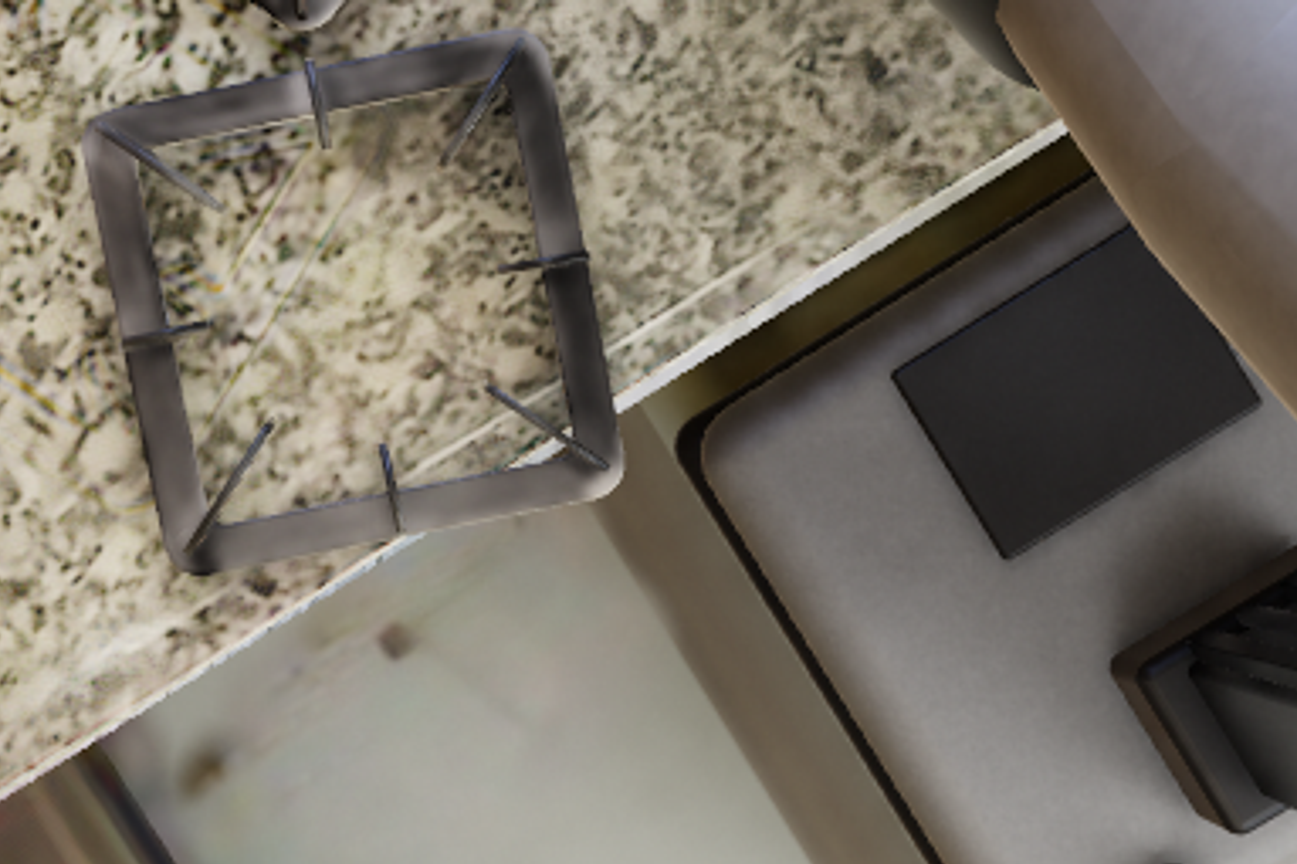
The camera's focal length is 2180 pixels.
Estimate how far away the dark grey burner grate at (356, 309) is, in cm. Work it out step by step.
True size ≈ 18.0 cm
Endpoints: (307, 61), (402, 538)
Apparent size = √((402 − 307)² + (538 − 61)²) = 486 px
Distance from the camera = focal length × true size / apparent size = 2180 × 18.0 / 486 = 80.7 cm
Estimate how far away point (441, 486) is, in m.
0.83
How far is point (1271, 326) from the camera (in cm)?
34.8
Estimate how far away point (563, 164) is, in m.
0.82
